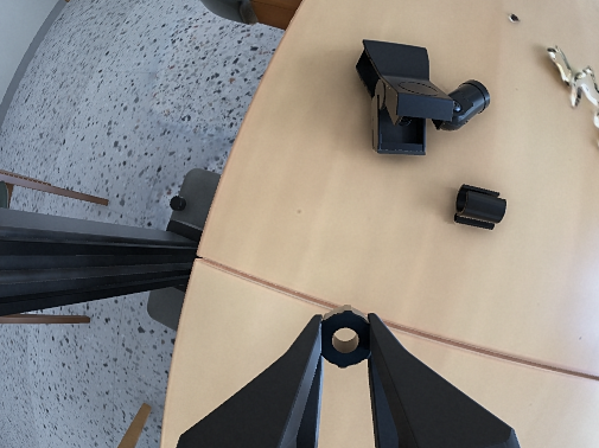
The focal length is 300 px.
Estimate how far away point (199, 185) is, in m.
0.756
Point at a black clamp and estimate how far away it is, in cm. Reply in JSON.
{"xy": [402, 127], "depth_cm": 16.3}
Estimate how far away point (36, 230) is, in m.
0.222
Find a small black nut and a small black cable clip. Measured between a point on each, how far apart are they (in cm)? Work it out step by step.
Small black nut: pixel (332, 349), depth ~ 10.3 cm
Small black cable clip: pixel (485, 205), depth ~ 14.8 cm
Offset across the image ~ 10.4 cm
Depth offset = 14.8 - 10.3 = 4.5 cm
Total distance = sqrt(offset across the image**2 + depth offset**2) = sqrt(10.4**2 + 4.5**2) = 11.3 cm
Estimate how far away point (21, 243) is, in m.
0.193
